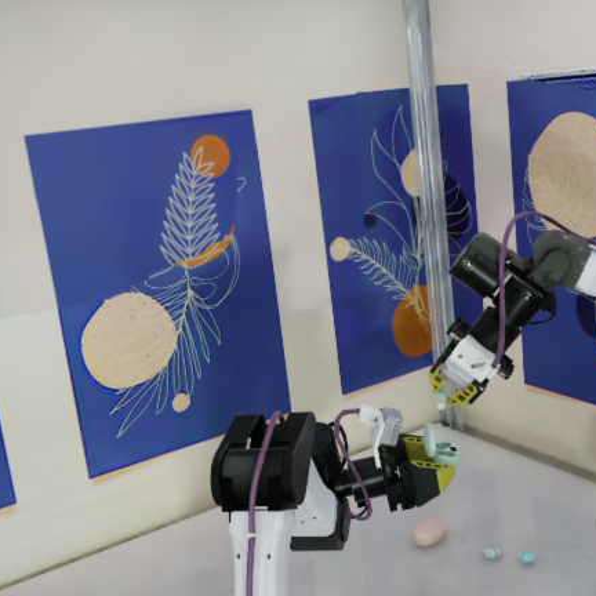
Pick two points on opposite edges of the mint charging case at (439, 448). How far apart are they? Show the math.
Physical size ≈ 6.3 cm
Opposite edges: (423, 434), (457, 464)
Size in the image = √((457 - 423)² + (464 - 434)²) = 45 px
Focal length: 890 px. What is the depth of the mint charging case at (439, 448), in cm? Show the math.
Depth = focal length · physical size / size in the image = 890 · 6.3 / 45 = 124.6 cm
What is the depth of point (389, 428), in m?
1.199
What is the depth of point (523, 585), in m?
1.343
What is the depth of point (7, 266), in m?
1.453
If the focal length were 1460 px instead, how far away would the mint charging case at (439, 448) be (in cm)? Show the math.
Depth = focal length · physical size / size in the image = 1460 · 6.3 / 45 = 204.4 cm
